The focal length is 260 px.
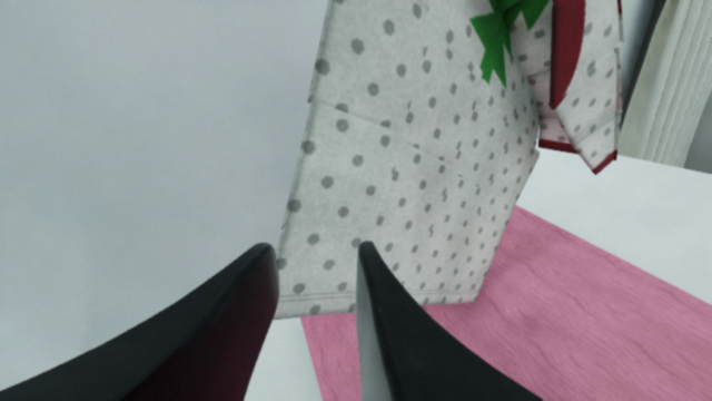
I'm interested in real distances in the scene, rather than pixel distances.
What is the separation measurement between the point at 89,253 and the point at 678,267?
866 millimetres

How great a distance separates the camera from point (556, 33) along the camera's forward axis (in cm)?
19.8

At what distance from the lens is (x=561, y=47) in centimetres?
20.6

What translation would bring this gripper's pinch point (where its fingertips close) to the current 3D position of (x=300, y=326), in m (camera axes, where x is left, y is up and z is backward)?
(0.094, -0.226, -0.419)

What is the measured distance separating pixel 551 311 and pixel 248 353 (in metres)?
0.38

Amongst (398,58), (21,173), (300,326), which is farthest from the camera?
(300,326)

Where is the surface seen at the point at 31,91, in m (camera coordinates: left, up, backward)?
(0.371, 0.124, -0.301)

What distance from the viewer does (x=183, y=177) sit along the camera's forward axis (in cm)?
40.6

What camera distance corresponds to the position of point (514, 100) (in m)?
0.27

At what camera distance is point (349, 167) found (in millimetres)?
172

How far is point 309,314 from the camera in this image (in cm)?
19.0

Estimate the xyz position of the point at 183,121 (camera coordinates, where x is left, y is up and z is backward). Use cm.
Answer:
(24.9, 11.3, -37.8)

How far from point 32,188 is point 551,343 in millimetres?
660

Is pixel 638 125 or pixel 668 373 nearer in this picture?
pixel 668 373

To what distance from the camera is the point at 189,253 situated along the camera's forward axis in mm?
457

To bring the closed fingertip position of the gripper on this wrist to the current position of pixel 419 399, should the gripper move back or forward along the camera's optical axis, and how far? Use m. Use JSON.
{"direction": "back", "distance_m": 0.065}

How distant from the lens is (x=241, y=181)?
44.9 cm

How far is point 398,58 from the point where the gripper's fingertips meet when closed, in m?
0.14

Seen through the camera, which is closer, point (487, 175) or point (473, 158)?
point (473, 158)

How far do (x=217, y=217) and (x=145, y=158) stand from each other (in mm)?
134

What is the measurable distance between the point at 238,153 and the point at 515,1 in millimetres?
396

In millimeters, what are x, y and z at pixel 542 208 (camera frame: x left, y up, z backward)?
(-385, -17, -542)

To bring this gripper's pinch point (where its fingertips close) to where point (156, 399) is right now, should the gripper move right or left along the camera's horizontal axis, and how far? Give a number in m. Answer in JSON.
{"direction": "left", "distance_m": 0.017}

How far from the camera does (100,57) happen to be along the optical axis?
315mm

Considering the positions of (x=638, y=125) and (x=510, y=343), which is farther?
(x=638, y=125)

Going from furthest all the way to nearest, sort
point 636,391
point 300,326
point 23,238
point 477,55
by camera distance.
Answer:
point 300,326, point 23,238, point 636,391, point 477,55

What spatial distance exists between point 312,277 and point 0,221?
0.45 m
